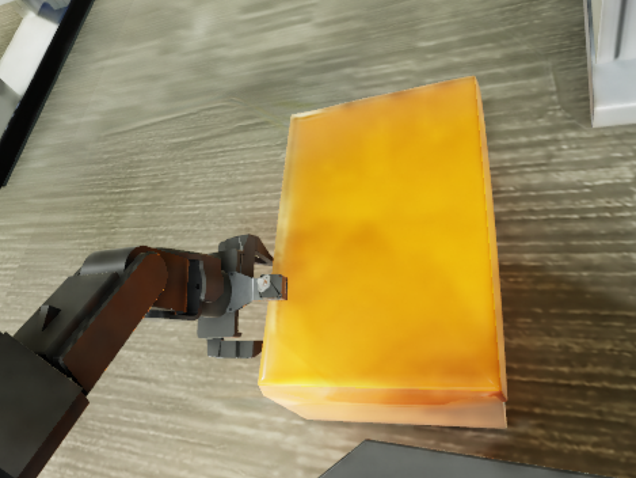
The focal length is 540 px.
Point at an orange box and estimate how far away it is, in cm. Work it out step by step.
Position in the image: (463, 410)
Opposite edges: (274, 401), (505, 412)
Apparent size = √((505 − 274)² + (412 − 401)²) = 231 px
Physical size ≈ 25.2 cm
Distance from the camera = focal length × physical size ÷ apparent size = 540 × 25.2 ÷ 231 = 58.9 cm
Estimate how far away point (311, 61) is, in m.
1.059
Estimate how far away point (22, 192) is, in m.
1.283
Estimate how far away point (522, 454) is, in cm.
59.9
